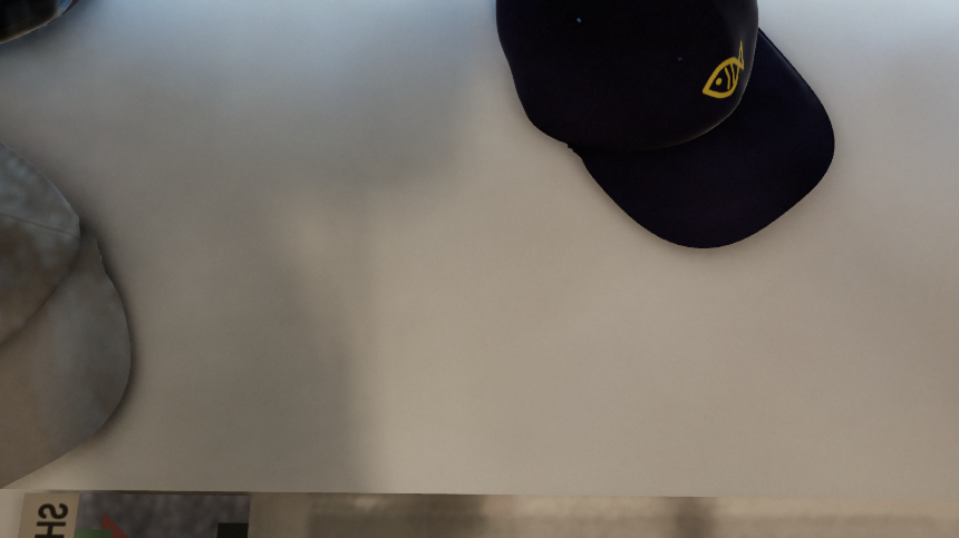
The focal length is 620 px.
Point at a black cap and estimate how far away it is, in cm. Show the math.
Pixel: (742, 127)
Edge pixels: (528, 118), (758, 10)
Apparent size = √((758 - 528)² + (118 - 10)²) = 254 px
Actual size ≈ 15.2 cm
Depth = focal length · actual size / apparent size = 620 · 15.2 / 254 = 37.1 cm
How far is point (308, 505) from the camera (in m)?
0.51
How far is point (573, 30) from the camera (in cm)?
35.9
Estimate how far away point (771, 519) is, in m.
0.53
